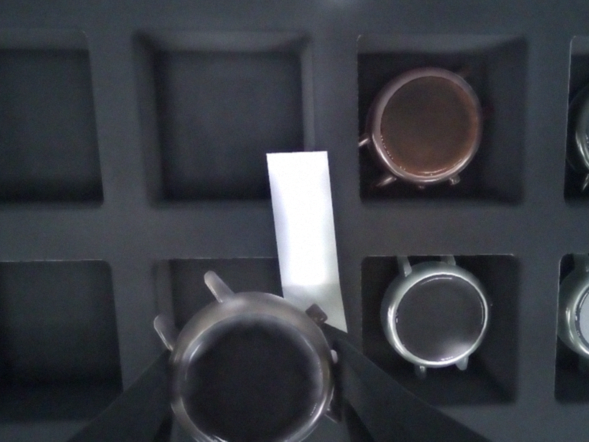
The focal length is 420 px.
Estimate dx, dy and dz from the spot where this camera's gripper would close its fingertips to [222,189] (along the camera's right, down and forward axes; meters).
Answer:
(-0.017, -0.051, 0.041)

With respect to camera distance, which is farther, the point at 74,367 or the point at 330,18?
the point at 74,367

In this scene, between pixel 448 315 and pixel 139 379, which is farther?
pixel 448 315

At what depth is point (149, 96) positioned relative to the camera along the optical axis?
0.137 m

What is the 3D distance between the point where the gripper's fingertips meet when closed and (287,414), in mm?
19

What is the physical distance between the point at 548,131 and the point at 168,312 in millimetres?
142

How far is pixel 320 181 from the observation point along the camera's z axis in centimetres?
13.1

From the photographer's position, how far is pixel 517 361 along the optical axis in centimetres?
15.1

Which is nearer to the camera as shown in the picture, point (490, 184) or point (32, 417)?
point (32, 417)

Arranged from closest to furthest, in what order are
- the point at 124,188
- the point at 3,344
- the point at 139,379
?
1. the point at 139,379
2. the point at 124,188
3. the point at 3,344

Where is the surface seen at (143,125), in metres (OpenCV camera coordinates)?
(-0.047, -0.030, 0.127)

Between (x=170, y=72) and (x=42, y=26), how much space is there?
42 millimetres

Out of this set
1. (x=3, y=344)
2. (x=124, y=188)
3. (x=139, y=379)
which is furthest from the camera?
(x=3, y=344)

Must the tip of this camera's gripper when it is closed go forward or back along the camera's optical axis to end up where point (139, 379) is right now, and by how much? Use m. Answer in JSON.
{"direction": "back", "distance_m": 0.026}

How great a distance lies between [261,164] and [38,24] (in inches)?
3.24

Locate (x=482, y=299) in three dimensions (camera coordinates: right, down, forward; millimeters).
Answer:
(69, 29, 159)

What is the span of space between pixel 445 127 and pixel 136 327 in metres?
0.124

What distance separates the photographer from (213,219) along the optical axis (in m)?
0.131

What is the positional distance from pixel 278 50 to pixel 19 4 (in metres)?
0.081

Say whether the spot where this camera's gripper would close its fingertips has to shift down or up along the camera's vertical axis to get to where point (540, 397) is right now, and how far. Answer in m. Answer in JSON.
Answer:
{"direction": "down", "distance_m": 0.023}

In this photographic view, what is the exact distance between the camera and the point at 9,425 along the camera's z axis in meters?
0.132

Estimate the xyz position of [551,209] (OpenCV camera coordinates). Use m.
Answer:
(0.084, -0.004, 0.144)

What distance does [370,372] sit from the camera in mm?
91

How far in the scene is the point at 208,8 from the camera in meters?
0.122

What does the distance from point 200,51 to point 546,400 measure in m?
0.174

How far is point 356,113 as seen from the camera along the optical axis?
0.132m

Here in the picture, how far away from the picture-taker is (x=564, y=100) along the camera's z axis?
13.9 centimetres
